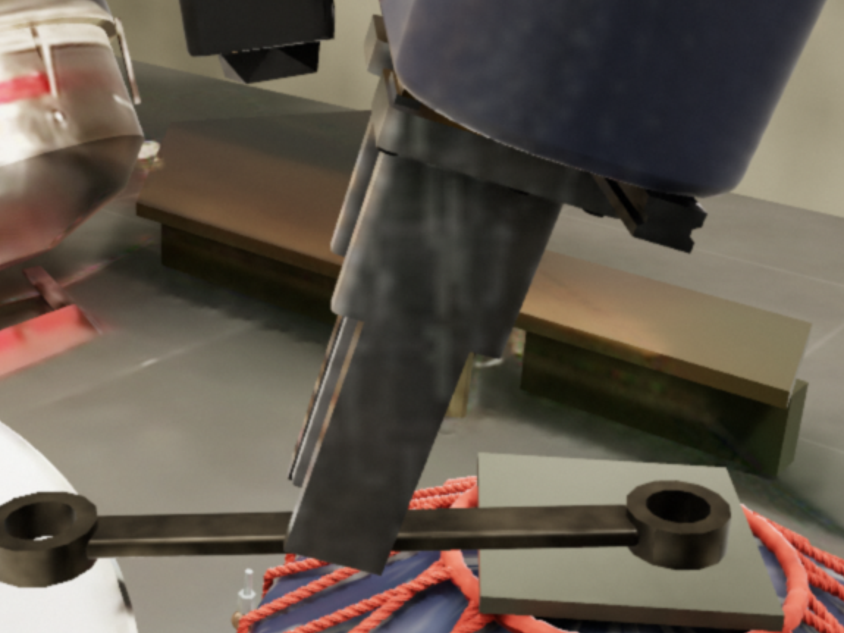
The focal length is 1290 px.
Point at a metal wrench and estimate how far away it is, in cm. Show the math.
Location: (696, 511)
Edges: (411, 508), (729, 528)
Apparent span = √((729 - 411)² + (528 - 508)²) = 319 px
True span ≈ 6.0 cm
Depth = focal length × true span / apparent span = 1290 × 6.0 / 319 = 24.3 cm
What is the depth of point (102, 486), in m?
1.36
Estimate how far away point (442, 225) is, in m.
0.21
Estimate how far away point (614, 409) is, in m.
1.53
